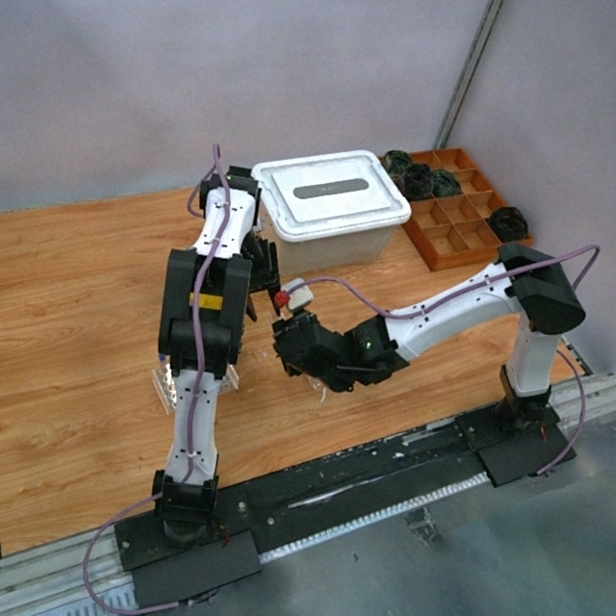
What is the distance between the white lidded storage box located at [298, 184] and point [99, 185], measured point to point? Roughly 45.7 centimeters
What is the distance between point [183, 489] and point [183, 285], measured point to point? Roughly 30.4 centimeters
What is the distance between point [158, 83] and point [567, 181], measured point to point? Roughly 87.2 centimeters
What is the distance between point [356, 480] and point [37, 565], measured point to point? Roughly 50.2 centimeters
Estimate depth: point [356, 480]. Roughly 104.5 centimeters
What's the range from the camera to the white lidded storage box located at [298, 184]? Roughly 125.5 centimeters
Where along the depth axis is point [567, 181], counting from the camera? Roughly 131.8 centimeters
